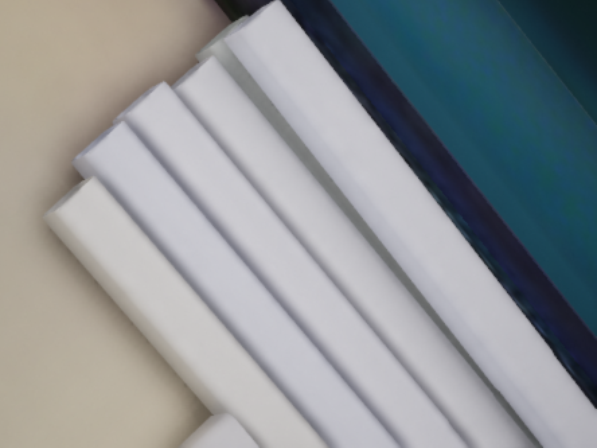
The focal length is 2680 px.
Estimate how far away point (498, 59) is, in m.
0.927
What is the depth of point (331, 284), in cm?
84.3
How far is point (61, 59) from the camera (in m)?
0.841
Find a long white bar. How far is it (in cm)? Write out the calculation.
Location: (217, 369)
Opposite edges: (160, 352), (210, 309)
Apparent span = √((210 − 160)² + (352 − 309)²) = 66 px
Actual span ≈ 2.1 cm
Depth = focal length × actual span / apparent span = 2680 × 2.1 / 66 = 85.3 cm
